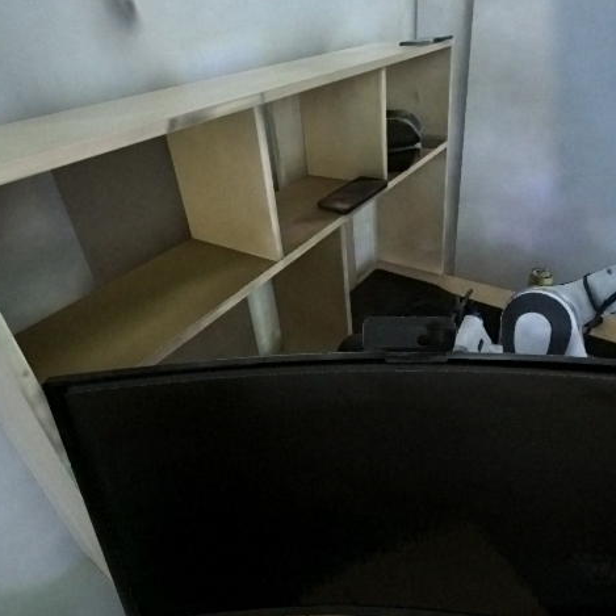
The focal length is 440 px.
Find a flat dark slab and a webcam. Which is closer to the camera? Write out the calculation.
Flat dark slab: at (338, 200), depth ≈ 92.8 cm
Webcam: at (396, 343), depth ≈ 42.6 cm
Depths: 42.6 < 92.8
Answer: webcam
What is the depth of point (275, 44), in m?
1.022
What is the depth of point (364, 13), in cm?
131.0
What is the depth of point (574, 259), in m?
1.600
